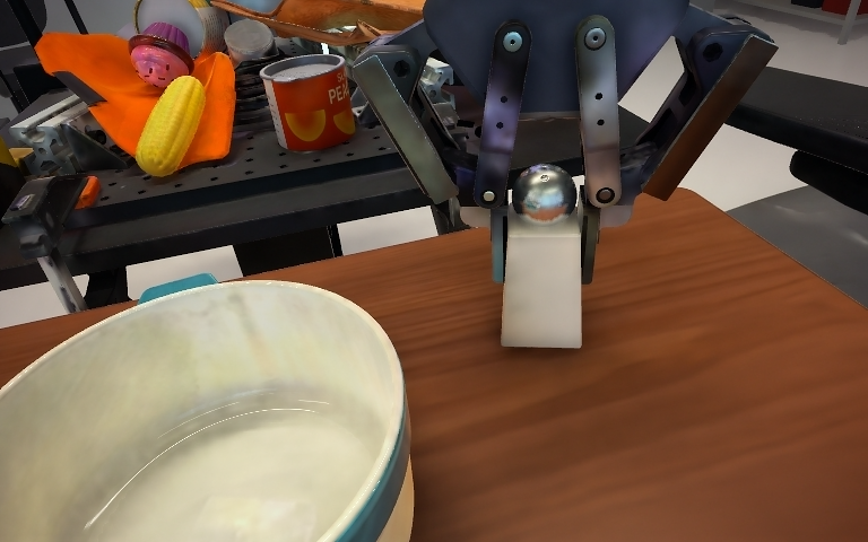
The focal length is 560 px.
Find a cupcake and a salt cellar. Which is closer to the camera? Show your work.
Cupcake: pixel (164, 41), depth ~ 44.8 cm
Salt cellar: pixel (540, 268), depth ~ 22.8 cm
Comparison: 22.8 < 44.8
Closer: salt cellar
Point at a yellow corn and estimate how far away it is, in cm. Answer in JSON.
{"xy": [161, 128], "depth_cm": 40.8}
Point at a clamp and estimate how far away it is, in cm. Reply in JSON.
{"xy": [38, 219], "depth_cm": 32.4}
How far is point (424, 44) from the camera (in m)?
0.19
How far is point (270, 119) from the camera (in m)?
0.50
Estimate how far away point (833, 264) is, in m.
0.66
